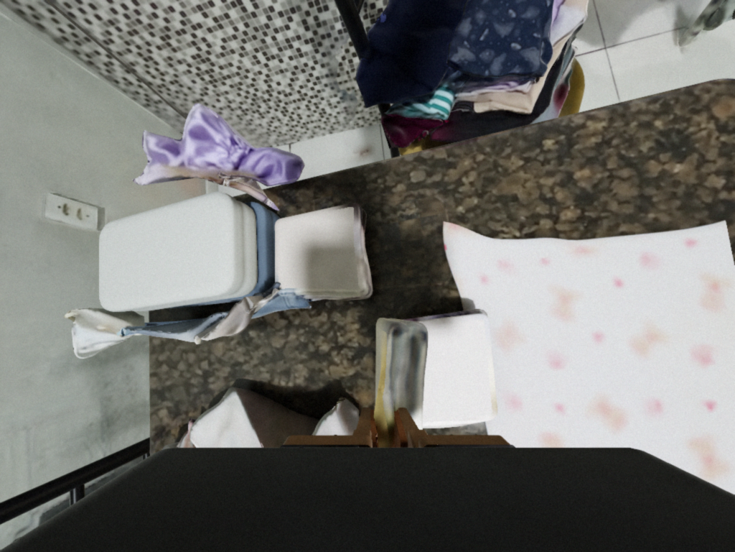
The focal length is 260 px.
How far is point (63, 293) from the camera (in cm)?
72.0
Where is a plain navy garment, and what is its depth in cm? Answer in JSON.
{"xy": [408, 67], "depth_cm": 42.2}
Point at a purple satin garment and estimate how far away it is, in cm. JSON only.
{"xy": [207, 134], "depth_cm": 24.4}
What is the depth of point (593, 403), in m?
0.261
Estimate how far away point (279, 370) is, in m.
0.339
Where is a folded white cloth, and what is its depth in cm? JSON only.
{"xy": [410, 353], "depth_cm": 14.9}
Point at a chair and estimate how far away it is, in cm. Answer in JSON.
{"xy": [352, 23], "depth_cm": 39.8}
